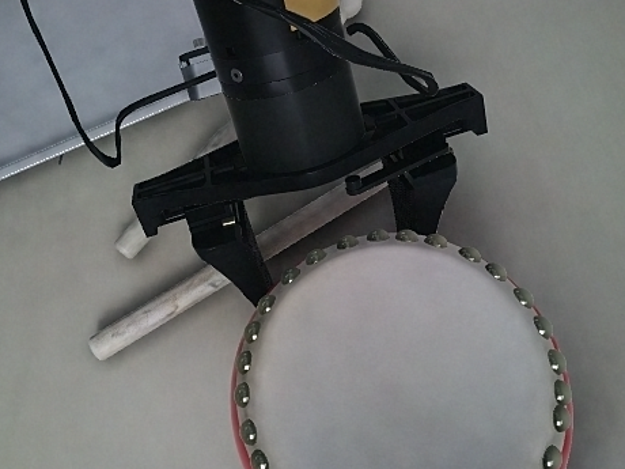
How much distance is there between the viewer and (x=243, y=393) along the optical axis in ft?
0.808

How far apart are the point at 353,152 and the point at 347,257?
0.157ft

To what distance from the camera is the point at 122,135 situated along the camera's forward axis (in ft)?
1.382

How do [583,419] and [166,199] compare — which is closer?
[166,199]

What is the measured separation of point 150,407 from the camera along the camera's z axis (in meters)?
0.352

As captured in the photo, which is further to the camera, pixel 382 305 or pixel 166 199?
pixel 166 199

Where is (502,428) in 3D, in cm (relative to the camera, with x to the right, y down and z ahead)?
(6.5, 6.7, 23.0)

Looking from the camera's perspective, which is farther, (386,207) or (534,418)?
(386,207)

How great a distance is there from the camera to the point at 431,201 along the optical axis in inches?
12.03

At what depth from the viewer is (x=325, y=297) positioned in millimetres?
254

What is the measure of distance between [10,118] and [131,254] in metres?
0.143

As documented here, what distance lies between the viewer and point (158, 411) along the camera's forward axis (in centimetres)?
35.1

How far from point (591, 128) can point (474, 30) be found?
0.319ft

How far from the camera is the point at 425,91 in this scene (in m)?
0.261

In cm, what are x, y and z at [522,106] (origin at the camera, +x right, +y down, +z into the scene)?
(12.6, -7.7, 40.0)

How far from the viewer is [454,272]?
0.253m

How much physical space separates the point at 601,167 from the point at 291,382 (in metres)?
0.238
